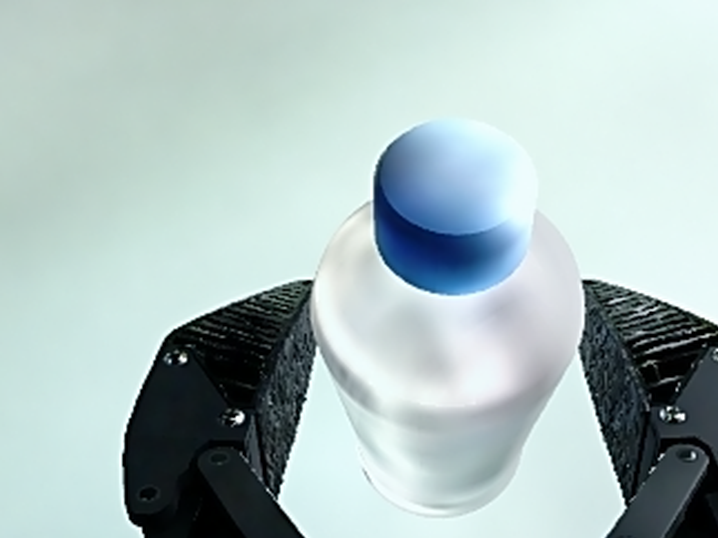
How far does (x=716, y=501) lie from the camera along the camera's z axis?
127mm

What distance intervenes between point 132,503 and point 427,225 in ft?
0.235

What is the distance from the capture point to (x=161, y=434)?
146mm

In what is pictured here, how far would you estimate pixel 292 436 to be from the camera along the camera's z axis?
0.181 metres

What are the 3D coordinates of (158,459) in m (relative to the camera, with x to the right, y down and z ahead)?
(-0.035, 0.034, 0.139)

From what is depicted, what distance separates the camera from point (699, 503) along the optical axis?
13.4 cm

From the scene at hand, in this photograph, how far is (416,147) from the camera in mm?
160

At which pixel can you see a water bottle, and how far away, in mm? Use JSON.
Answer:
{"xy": [439, 385], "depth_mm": 171}

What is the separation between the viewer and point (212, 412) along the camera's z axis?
5.96 inches

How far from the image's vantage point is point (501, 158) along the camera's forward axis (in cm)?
15.7

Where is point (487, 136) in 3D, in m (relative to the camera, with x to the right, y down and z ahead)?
(0.026, -0.026, 0.160)

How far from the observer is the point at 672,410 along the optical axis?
5.60 inches
